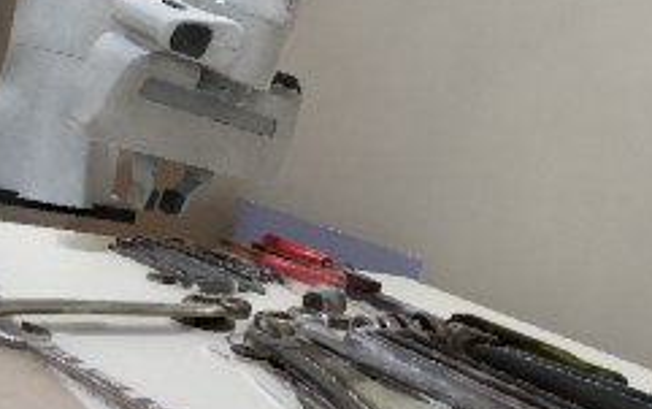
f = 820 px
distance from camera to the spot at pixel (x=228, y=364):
38.9 cm
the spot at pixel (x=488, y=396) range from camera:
40.1 cm
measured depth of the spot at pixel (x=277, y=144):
67.7 cm
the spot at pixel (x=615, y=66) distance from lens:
79.9 cm
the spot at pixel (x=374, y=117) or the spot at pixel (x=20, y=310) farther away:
the spot at pixel (x=374, y=117)
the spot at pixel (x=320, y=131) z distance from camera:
112.0 cm
